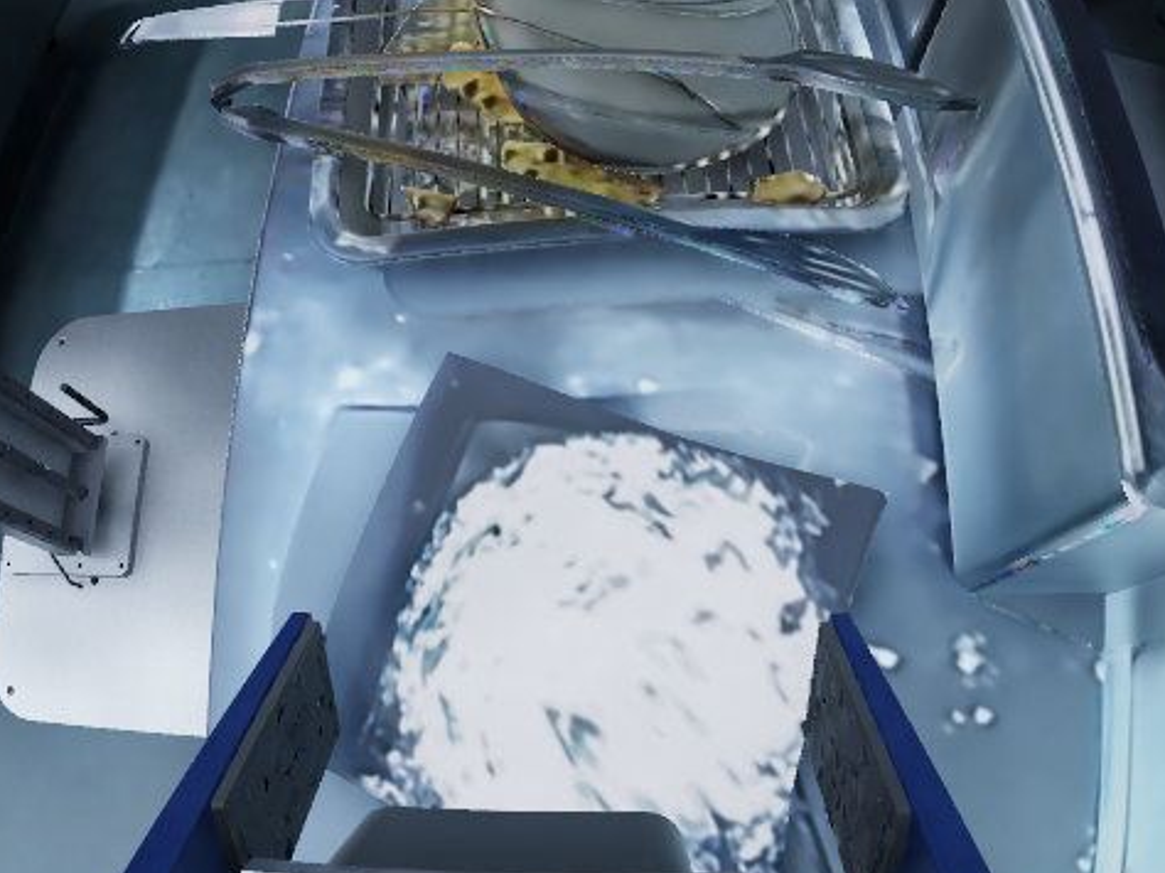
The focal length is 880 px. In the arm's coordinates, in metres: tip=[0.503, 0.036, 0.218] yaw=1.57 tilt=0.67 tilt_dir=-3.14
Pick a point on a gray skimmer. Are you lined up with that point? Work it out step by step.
Gray skimmer: pixel (716, 11)
Spot straight below the gripper: (586, 713)
Offset right in the picture ≈ 0.064 m
Offset up in the picture ≈ 0.344 m
Picture right, in the arm's axes = (cos(yaw), sin(yaw)) = (cos(1.57), sin(1.57)) = (0.001, 1.000)
Picture up, in the arm's axes = (-sin(yaw), cos(yaw)) = (-1.000, 0.001)
Move = offset right * picture right + offset up * picture up = 0.064 * (0.001, 1.000) + 0.344 * (-1.000, 0.001) = (-0.344, 0.064) m
Target = tip + move = (0.503, 0.036) + (-0.344, 0.064) = (0.159, 0.100) m
Length of the move = sqrt((-0.344)^2 + 0.064^2) = 0.350 m
Lined up (within 0.02 m)? 0.350 >= 0.02, so no
